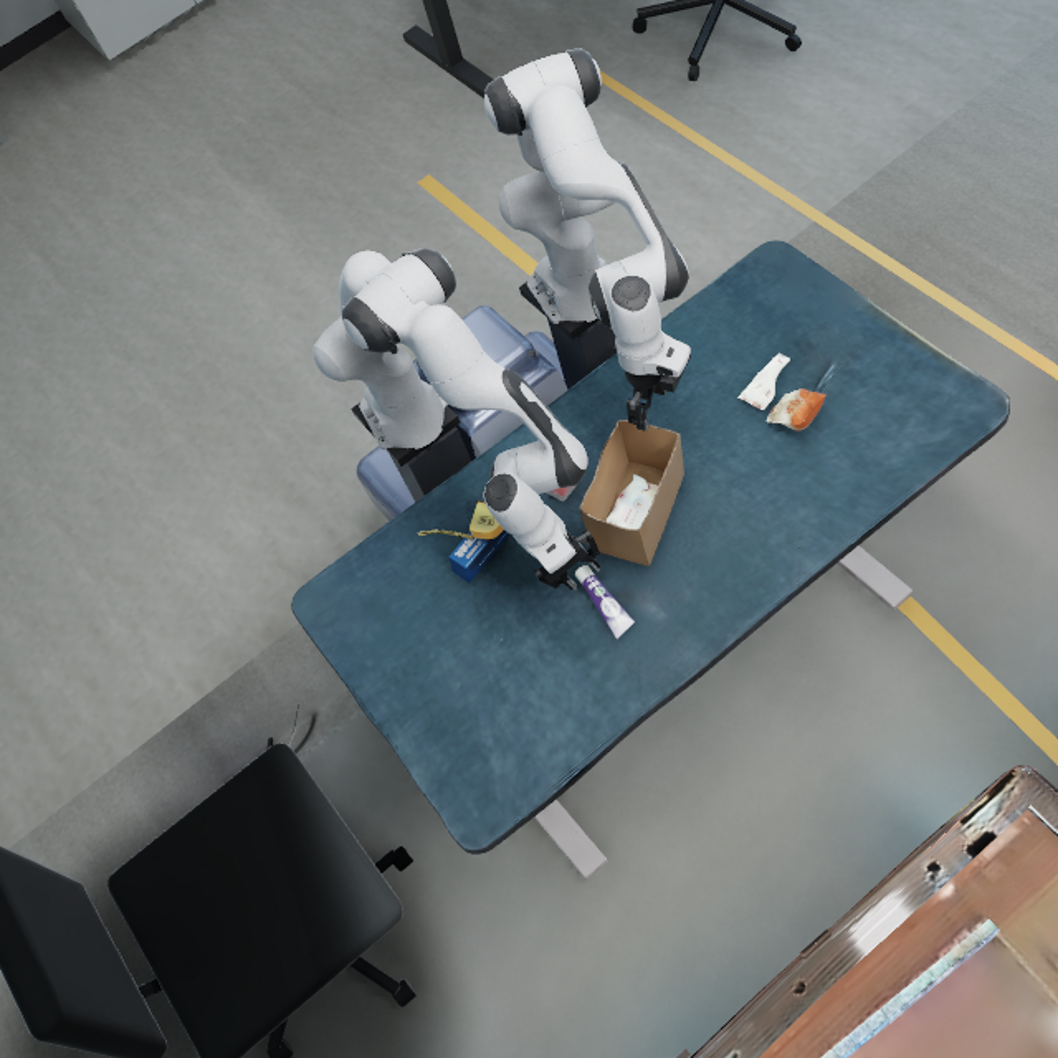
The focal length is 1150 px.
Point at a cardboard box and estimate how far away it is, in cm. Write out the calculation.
Location: (655, 448)
Opposite edges: (608, 554), (656, 426)
Size in the image = sqrt((656 - 608)^2 + (554 - 426)^2) = 137 px
Real size ≈ 27.7 cm
Depth = focal length * real size / size in the image = 1150 * 27.7 / 137 = 232.5 cm
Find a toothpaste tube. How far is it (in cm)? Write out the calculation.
Location: (597, 594)
Opposite edges: (583, 580), (625, 629)
Size in the image = sqrt((625 - 583)^2 + (629 - 580)^2) = 65 px
Real size ≈ 13.3 cm
Depth = focal length * real size / size in the image = 1150 * 13.3 / 65 = 235.3 cm
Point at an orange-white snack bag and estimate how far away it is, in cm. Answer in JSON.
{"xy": [804, 402], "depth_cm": 238.9}
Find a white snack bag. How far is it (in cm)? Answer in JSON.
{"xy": [771, 371], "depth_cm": 250.8}
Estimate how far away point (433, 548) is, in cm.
247.1
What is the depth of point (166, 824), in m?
3.09
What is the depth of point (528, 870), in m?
2.83
